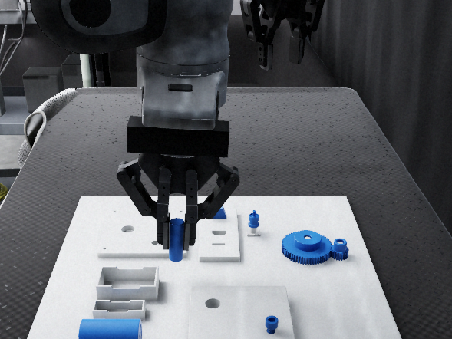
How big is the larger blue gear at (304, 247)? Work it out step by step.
Actual size ≈ 5.9 cm
Opposite edges: (281, 247), (329, 247)
Size in pixels = 329 − 281 = 48 px
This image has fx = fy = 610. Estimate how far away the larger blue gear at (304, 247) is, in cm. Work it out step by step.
Distance from the camera = focal length × actual size ÷ size in pixels = 610 × 5.9 ÷ 48 = 75.0 cm
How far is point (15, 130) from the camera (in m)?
1.948
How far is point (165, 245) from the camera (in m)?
0.678
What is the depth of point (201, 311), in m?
0.643
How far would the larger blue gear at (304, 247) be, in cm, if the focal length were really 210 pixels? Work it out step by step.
Distance from the camera = focal length × actual size ÷ size in pixels = 210 × 5.9 ÷ 48 = 25.8 cm
